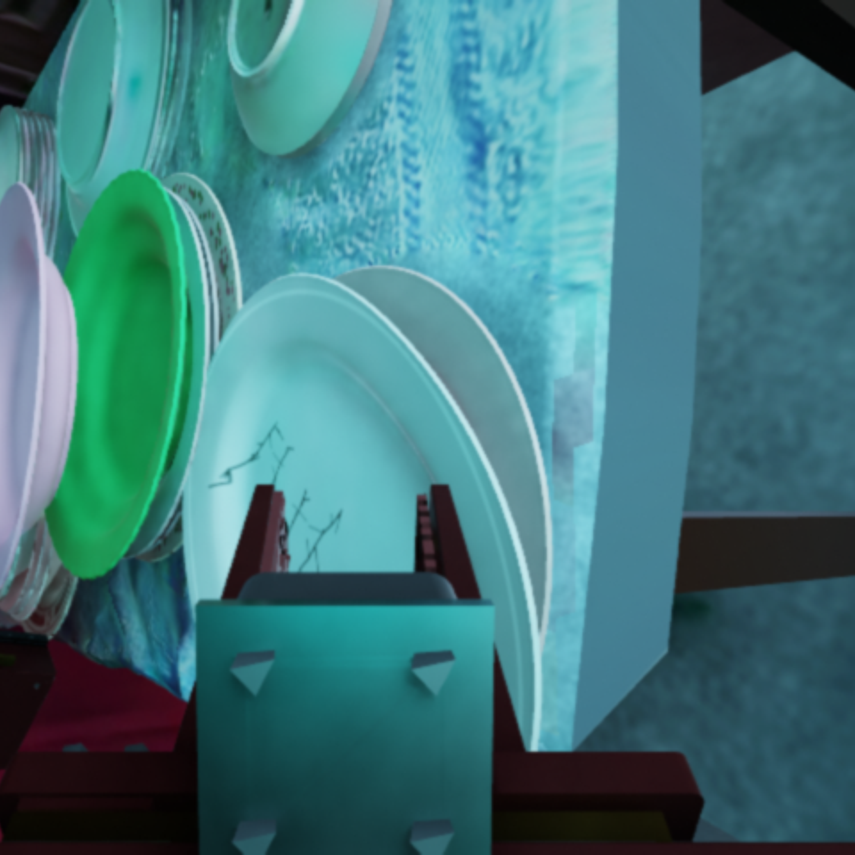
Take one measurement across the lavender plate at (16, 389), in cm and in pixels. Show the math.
True size ≈ 18.7 cm
Edges: (6, 578), (33, 196)
Size in pixels = √((33 - 6)² + (578 - 196)²) = 383 px
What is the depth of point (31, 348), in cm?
49.1
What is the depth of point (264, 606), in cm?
7.3
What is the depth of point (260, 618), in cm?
7.3
